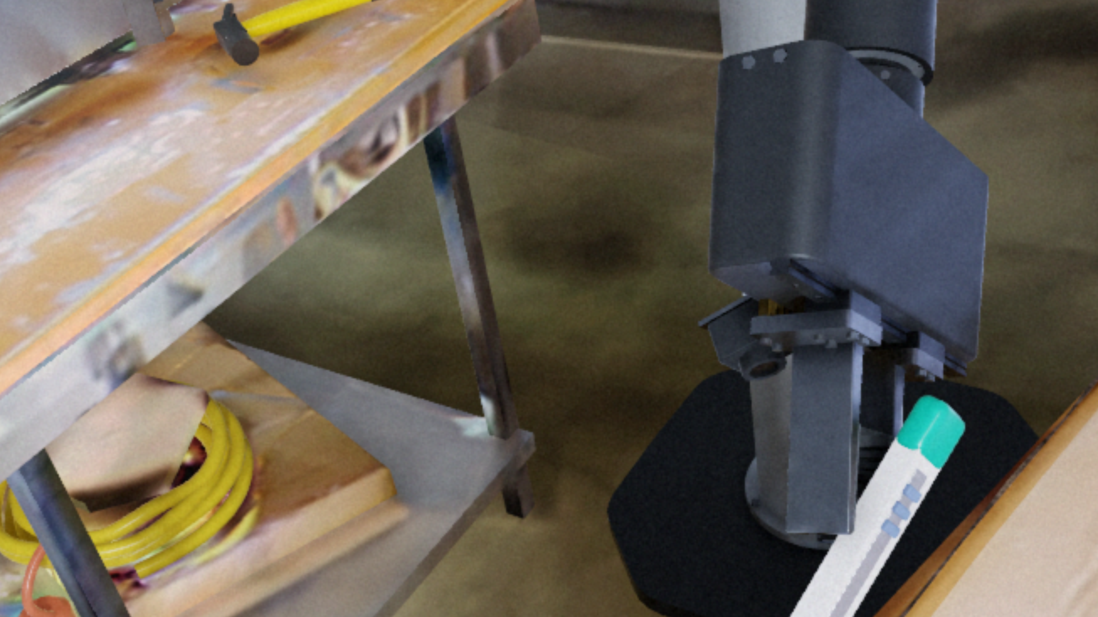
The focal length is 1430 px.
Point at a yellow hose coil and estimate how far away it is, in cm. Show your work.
Location: (207, 490)
Endpoints: (124, 564), (243, 430)
Size in pixels = sqrt((243 - 124)^2 + (564 - 430)^2) = 179 px
Actual size: about 22.4 cm
Depth = focal length * actual size / size in pixels = 1430 * 22.4 / 179 = 178.9 cm
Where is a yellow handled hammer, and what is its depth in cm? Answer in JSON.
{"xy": [264, 24], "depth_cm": 137.8}
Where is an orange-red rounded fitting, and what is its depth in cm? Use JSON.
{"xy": [46, 616], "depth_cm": 161.2}
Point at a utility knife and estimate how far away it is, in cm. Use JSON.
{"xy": [826, 599], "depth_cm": 47.8}
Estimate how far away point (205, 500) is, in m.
1.684
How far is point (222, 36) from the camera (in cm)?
135.7
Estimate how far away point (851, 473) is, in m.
0.479
